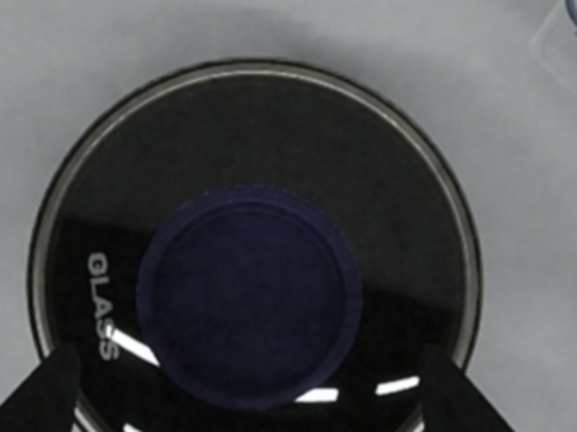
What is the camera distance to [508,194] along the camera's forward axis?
0.304 meters

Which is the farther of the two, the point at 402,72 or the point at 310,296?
the point at 402,72

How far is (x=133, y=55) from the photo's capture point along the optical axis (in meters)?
0.301

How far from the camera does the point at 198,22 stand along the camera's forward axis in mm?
303

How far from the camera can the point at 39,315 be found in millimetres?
198

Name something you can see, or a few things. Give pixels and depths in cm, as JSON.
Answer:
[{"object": "glass saucepan lid", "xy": [268, 233], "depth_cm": 15.9}]

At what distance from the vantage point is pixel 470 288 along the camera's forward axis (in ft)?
0.676

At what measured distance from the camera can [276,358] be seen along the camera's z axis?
157 millimetres

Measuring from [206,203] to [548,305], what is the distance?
22.9 cm

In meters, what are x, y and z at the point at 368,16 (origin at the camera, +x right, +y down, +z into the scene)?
(0.044, -0.110, 0.306)

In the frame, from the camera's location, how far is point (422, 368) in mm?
138

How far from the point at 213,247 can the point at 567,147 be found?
23.9 centimetres

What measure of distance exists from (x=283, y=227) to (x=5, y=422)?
0.088 metres

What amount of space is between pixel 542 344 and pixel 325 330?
0.652ft

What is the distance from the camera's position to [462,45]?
0.308 meters

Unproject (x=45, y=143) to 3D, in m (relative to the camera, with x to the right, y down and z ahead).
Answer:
(-0.131, -0.042, 0.297)
